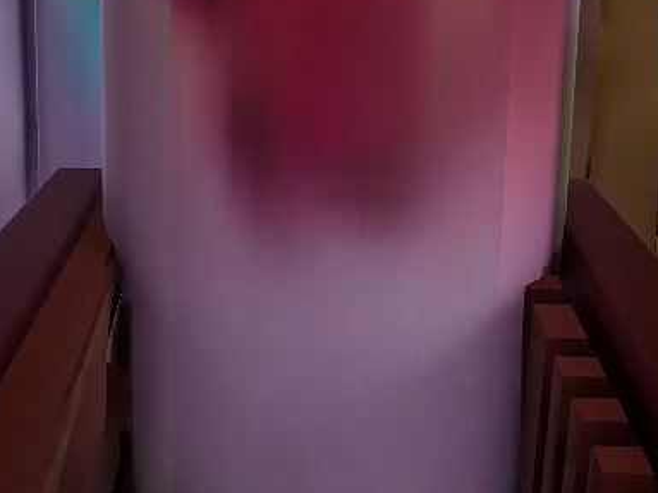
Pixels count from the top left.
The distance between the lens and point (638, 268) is 6.2 cm.
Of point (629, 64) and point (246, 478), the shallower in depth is point (246, 478).
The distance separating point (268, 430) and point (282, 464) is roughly 0.2 cm.
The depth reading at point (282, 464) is 6.1 cm.
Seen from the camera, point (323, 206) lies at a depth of 5.7 cm.
